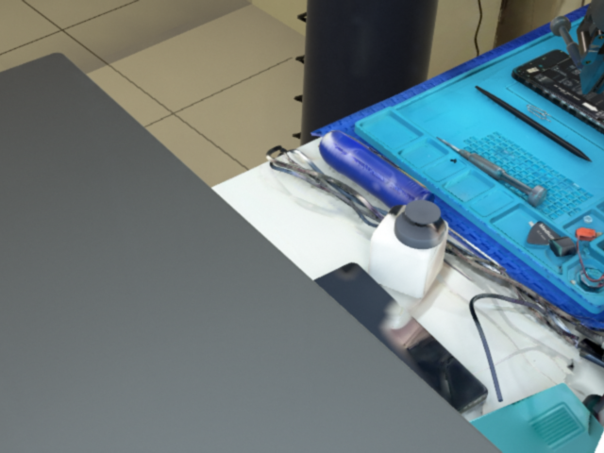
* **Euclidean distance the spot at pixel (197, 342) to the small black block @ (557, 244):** 48.2 cm
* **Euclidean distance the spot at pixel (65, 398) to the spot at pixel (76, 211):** 12.1 cm
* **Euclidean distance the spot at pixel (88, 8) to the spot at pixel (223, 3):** 34.3 cm
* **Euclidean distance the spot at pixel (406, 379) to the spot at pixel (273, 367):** 5.9 cm
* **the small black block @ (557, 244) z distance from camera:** 87.6 cm
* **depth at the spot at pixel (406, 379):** 46.1 cm
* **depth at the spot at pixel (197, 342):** 47.2 cm
